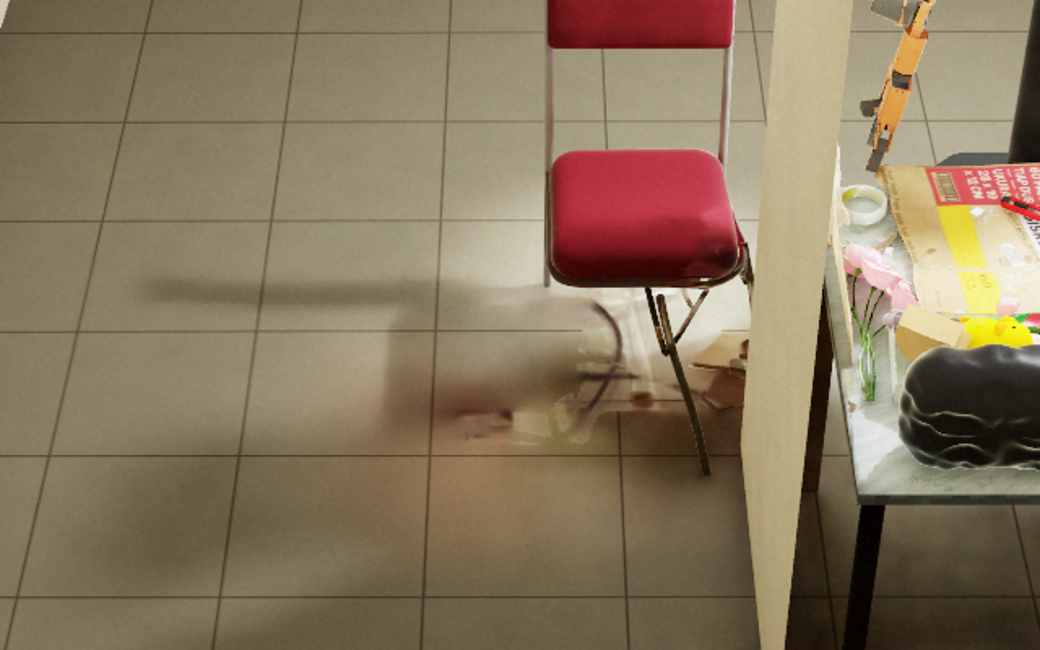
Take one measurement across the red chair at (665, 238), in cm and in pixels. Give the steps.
Actual size ≈ 41.2 cm
Endpoints: (544, 238), (743, 238)
Apparent size = 743 - 544 = 199 px
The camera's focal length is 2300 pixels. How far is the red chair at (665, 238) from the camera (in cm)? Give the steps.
Distance = focal length × actual size / apparent size = 2300 × 41.2 / 199 = 476.2 cm
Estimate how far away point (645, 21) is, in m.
4.73
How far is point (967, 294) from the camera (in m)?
4.15
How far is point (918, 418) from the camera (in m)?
3.72
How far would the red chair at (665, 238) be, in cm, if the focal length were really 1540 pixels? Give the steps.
Distance = focal length × actual size / apparent size = 1540 × 41.2 / 199 = 318.8 cm
